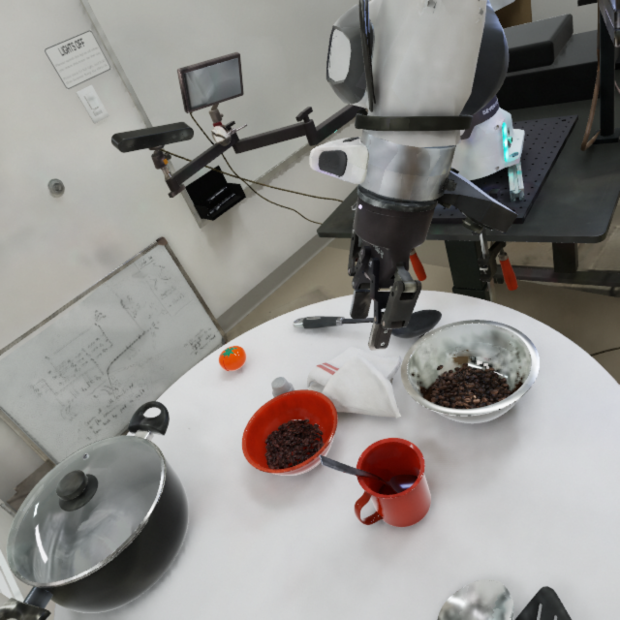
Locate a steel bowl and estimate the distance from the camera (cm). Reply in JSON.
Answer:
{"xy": [493, 350], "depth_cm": 82.0}

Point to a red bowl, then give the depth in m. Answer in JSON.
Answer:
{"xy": [255, 449], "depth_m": 0.828}

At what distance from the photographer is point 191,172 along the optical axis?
1142 millimetres

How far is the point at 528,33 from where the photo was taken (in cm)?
134.6

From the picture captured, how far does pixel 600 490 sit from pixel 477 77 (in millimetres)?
512

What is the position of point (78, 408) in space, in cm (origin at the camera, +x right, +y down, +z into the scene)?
(-93.8, 39.9, 203.9)

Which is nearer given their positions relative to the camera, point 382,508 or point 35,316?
point 382,508

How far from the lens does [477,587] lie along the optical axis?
570 millimetres

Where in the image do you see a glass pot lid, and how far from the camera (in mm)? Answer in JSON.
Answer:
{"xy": [108, 488], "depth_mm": 729}

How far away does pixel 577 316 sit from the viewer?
1.84 m

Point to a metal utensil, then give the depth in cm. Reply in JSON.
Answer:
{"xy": [397, 486], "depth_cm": 69.7}

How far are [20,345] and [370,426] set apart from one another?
1582mm

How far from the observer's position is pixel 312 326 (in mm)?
1067

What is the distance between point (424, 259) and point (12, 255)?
1756 millimetres

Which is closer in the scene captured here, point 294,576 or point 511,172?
point 294,576

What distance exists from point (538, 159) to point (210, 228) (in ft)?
5.18

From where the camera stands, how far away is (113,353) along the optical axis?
2.10 m

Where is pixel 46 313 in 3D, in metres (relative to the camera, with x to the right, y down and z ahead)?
(-1.004, 0.013, 1.917)

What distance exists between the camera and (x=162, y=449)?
0.95 metres

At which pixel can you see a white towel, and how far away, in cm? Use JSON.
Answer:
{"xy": [354, 384], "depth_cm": 84.2}

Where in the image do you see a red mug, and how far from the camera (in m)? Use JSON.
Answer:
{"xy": [386, 460], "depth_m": 0.710}

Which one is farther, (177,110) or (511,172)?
(177,110)

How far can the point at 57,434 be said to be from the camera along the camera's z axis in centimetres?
199.7
